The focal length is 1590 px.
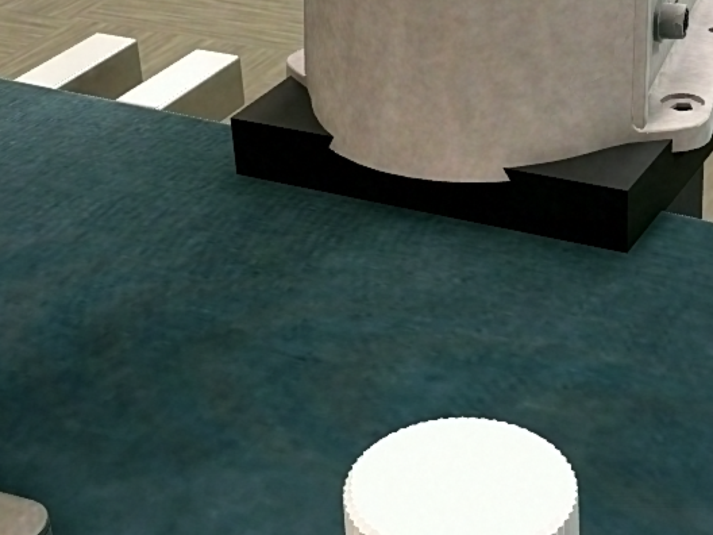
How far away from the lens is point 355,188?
0.627 m

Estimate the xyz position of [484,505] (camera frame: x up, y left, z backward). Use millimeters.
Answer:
(-30, -16, -203)

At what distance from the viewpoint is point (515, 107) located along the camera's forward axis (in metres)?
0.581

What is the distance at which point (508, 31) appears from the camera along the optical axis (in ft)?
1.873

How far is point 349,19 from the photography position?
600 millimetres

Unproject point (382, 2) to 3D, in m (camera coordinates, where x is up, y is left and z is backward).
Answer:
(0.098, -0.010, -0.581)

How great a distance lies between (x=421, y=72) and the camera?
0.582 m

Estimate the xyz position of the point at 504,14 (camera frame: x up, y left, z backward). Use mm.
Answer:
(91, -53, -568)

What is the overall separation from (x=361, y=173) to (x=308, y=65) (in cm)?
6.1

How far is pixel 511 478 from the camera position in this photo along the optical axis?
0.207 metres

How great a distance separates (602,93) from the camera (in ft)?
1.924

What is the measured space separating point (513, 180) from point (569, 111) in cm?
3.3

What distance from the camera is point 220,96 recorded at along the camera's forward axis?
853 mm

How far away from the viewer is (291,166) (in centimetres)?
63.9
